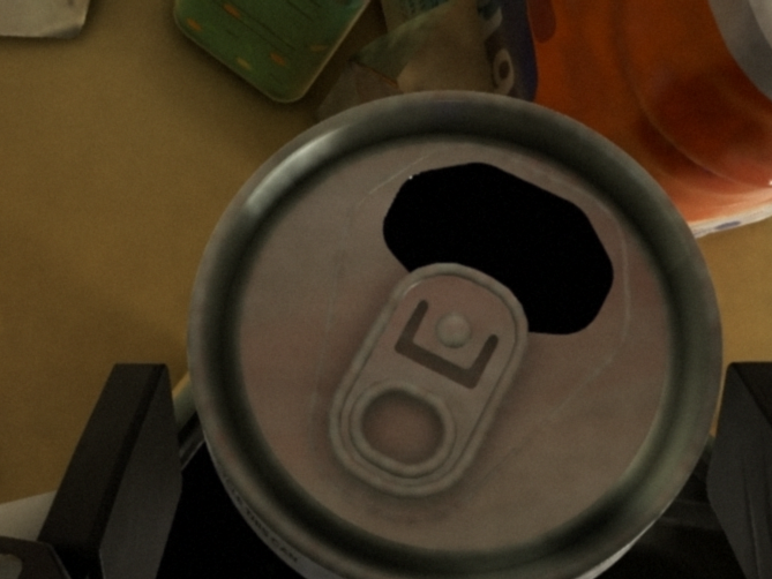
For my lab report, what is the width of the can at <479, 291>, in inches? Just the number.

2.2

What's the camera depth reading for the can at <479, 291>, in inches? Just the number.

4.0

